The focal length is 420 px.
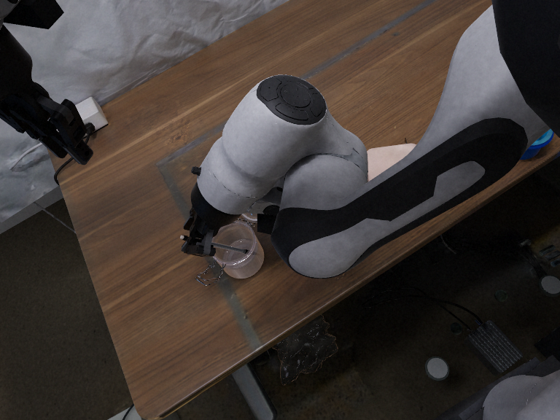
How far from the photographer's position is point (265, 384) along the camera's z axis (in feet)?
4.867

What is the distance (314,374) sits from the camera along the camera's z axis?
1.469m

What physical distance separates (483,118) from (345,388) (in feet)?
4.266

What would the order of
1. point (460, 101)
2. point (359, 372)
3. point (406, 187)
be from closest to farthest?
point (460, 101) < point (406, 187) < point (359, 372)

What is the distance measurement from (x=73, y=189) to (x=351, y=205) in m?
0.756

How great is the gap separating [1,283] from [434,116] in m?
2.141

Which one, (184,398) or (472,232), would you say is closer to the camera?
(184,398)

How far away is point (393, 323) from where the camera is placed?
1503 millimetres

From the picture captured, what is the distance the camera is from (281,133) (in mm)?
408

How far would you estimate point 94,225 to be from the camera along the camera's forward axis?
0.869 meters

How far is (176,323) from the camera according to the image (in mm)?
729

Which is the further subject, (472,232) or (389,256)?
(472,232)

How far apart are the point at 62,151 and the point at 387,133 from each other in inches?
23.07

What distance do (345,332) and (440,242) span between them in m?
0.492

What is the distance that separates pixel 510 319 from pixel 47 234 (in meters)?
1.996

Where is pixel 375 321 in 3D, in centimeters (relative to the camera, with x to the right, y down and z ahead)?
(34.5, 40.3, 151.7)

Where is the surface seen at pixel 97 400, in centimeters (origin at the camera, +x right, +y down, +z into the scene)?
(-68.1, 71.0, 157.0)

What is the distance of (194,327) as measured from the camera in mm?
719

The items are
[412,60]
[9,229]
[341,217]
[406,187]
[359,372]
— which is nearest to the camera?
[406,187]

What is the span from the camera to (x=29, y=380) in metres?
1.660

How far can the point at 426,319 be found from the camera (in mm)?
1487

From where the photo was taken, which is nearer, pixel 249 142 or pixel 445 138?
pixel 445 138

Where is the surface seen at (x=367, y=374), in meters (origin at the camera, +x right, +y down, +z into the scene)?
(0.297, 0.561, 1.437)
